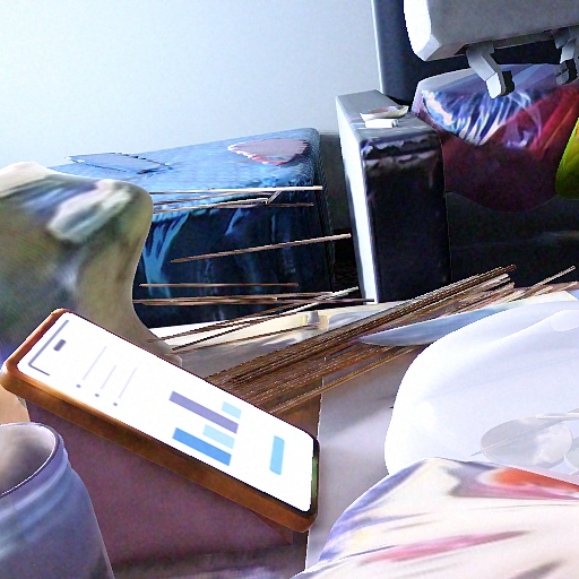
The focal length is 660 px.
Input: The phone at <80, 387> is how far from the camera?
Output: Roughly 0.32 m.
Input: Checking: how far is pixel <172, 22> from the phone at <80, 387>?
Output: That's roughly 1.81 m.
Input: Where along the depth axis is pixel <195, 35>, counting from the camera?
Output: Roughly 1.93 m from the viewpoint.
